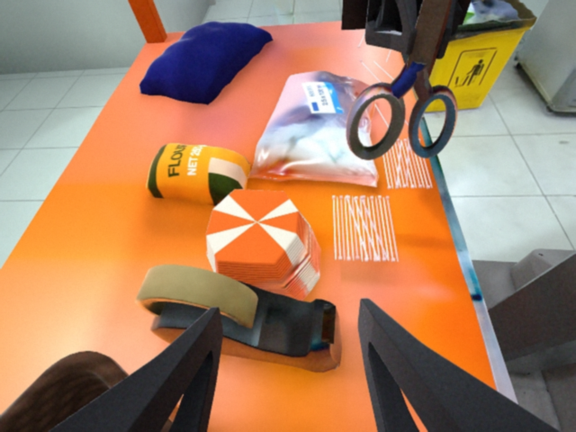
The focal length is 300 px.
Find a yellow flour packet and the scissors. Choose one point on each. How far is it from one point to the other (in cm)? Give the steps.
Yellow flour packet: at (201, 164), depth ≈ 40.6 cm
Scissors: at (422, 69), depth ≈ 19.4 cm
Difference across the image ≈ 20.8 cm
Depth difference = 40.6 - 19.4 = 21.2 cm
Straight-line distance = sqrt(difference across the image^2 + depth difference^2) = sqrt(20.8^2 + 21.2^2) = 29.7 cm
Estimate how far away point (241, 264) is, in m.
0.27
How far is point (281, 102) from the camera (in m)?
0.50
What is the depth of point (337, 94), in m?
0.47
